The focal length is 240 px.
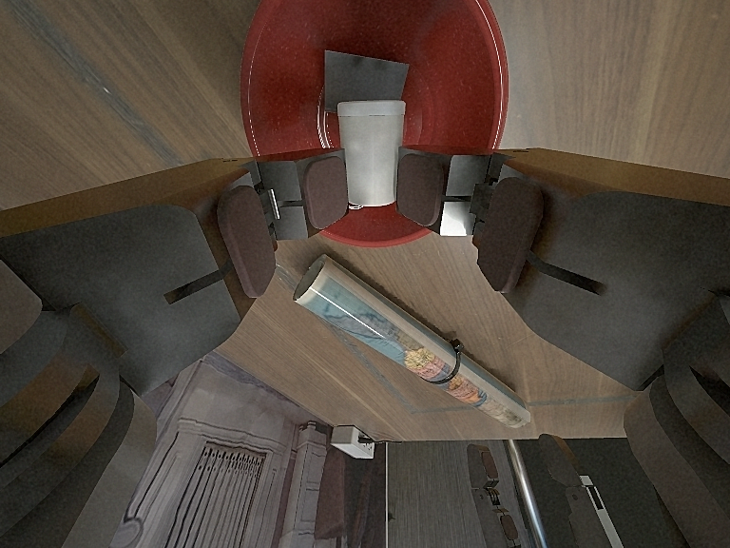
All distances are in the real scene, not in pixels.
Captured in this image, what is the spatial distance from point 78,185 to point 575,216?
0.420 metres

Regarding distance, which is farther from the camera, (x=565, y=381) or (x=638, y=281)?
(x=565, y=381)

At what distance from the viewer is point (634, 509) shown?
1.081 meters

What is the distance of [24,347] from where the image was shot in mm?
30

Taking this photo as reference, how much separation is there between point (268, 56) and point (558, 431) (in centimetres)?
81.7

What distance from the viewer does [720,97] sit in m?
0.158

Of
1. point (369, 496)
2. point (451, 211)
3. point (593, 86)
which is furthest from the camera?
point (369, 496)

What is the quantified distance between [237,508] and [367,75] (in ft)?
2.126

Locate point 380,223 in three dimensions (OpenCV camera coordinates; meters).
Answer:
(0.014, -0.045, 0.207)

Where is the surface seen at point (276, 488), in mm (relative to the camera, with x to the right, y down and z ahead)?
(-187, 451, 499)

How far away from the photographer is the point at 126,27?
16.8 centimetres

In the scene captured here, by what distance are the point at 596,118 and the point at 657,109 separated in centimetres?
3.7

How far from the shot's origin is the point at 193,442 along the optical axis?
0.400m

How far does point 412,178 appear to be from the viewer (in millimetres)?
111

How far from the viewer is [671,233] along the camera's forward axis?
3.7 centimetres

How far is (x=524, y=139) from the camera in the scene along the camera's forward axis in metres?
0.185
